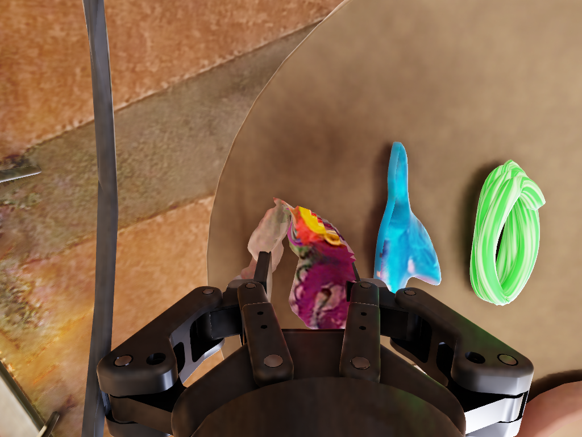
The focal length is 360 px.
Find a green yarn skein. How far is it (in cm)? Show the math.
Pixel: (502, 283)
Edges: (496, 304), (517, 164)
Apparent size = sqrt((517 - 496)^2 + (304 - 164)^2) = 142 px
Real size ≈ 9.2 cm
Depth = focal length * real size / apparent size = 360 * 9.2 / 142 = 23.3 cm
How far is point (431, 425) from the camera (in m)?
0.068
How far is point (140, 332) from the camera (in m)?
0.126
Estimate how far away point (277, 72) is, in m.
0.232
